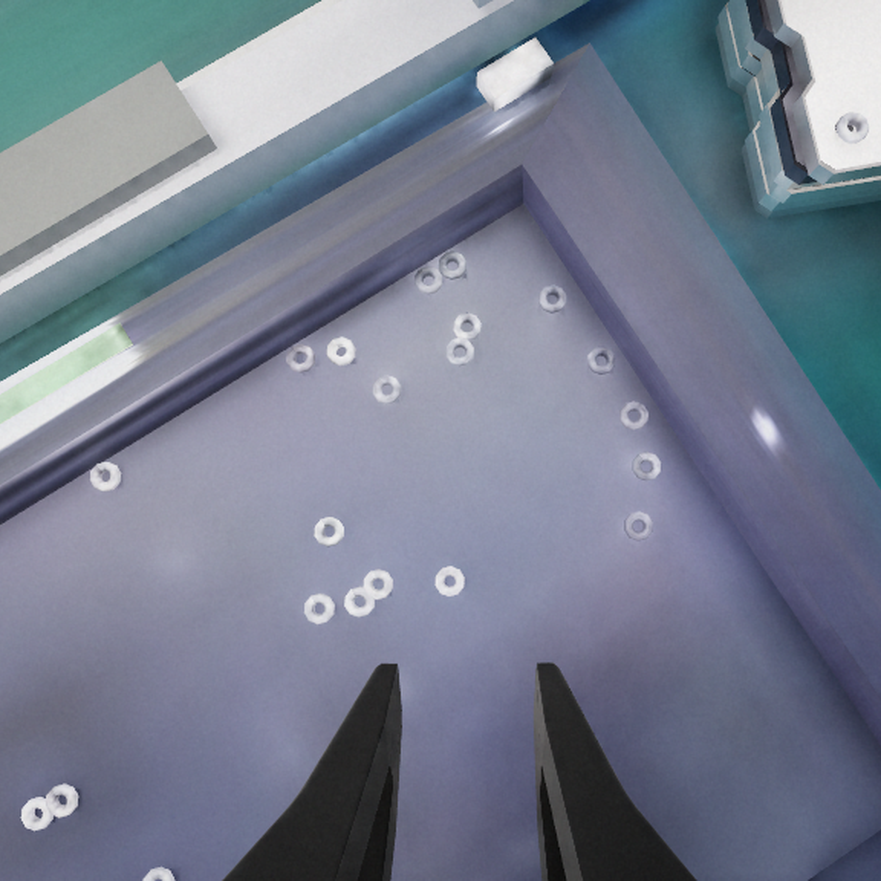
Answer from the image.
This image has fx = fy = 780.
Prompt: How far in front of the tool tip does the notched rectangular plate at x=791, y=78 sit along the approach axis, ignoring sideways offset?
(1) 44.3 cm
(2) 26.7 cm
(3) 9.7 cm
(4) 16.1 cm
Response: 3

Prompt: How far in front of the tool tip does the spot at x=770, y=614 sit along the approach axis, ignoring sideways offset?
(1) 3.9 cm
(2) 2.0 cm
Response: 1

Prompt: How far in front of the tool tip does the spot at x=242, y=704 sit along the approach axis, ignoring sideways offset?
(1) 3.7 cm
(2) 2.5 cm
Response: 2

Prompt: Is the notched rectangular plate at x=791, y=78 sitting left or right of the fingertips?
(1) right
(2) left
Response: 1

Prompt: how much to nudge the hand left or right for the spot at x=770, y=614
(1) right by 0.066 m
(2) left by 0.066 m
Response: 1

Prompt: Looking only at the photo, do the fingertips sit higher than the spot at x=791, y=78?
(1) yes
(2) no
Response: 2

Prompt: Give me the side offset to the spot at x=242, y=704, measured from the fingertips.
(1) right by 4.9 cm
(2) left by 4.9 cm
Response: 2

